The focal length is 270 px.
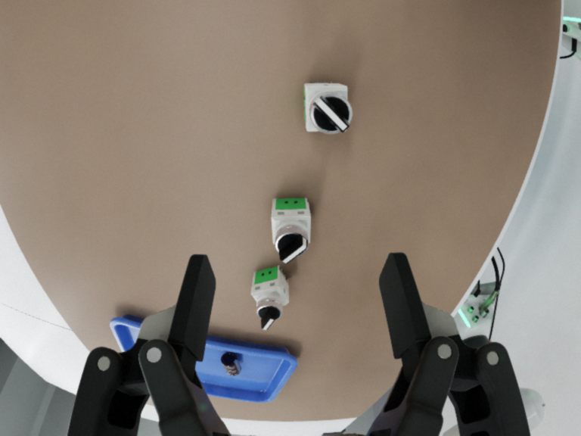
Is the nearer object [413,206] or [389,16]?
[389,16]

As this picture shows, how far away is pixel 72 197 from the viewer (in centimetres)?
25.8

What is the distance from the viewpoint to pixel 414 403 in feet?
0.175

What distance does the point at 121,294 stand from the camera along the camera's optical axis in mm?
351

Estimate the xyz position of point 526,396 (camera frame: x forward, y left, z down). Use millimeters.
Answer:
(292, -462, 348)

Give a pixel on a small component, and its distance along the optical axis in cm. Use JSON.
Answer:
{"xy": [234, 367], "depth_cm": 41.0}

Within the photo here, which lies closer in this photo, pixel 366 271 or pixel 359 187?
pixel 359 187

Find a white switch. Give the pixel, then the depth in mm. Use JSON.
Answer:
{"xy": [295, 242], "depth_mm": 215}

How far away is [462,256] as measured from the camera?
0.318 metres

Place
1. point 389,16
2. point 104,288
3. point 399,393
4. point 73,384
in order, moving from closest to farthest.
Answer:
point 399,393 → point 389,16 → point 104,288 → point 73,384

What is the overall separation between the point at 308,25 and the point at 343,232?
21.0cm

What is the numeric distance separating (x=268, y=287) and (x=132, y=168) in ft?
0.638

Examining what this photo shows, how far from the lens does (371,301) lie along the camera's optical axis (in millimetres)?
358

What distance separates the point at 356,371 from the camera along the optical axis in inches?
19.28

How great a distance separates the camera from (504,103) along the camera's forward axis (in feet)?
0.671

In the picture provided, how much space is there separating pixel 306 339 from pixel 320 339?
0.074 ft

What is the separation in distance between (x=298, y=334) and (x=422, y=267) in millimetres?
215

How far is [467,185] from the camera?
0.851ft

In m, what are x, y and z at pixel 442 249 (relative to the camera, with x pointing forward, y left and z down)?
(0.310, -0.199, 0.041)
